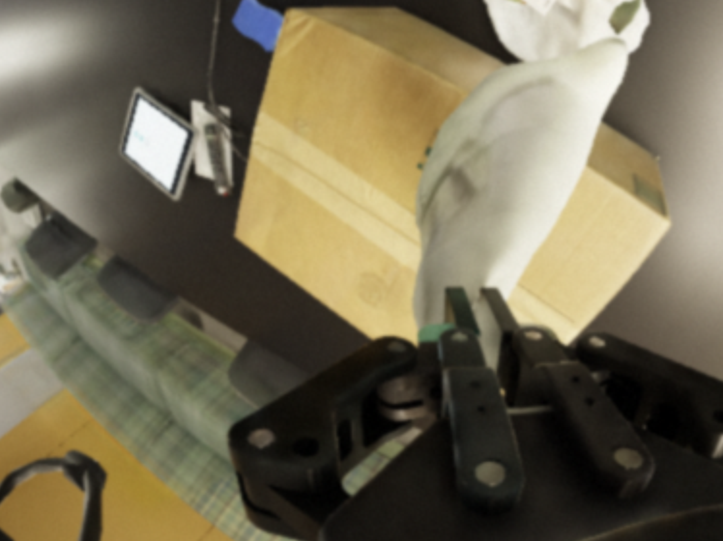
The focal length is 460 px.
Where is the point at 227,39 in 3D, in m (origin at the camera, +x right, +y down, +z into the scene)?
(-0.288, -0.475, 0.838)

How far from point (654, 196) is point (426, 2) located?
450 millimetres

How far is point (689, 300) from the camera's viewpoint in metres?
0.610

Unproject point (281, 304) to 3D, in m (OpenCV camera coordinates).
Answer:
(-0.204, 0.087, 1.151)

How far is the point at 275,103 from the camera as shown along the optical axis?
0.518m

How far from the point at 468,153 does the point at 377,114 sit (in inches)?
9.85

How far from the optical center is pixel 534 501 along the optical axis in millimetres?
70

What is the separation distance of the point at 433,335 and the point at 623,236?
1.106 ft

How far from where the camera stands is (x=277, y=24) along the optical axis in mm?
705

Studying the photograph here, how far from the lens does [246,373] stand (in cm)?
129.4

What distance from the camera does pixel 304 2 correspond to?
0.712 metres

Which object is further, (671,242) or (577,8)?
(671,242)

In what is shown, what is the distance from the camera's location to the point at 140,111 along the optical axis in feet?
3.314

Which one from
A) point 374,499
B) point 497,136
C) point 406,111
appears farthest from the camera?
point 406,111

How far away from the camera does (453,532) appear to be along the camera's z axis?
66 mm

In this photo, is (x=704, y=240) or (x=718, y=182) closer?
(x=718, y=182)

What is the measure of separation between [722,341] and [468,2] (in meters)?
0.699
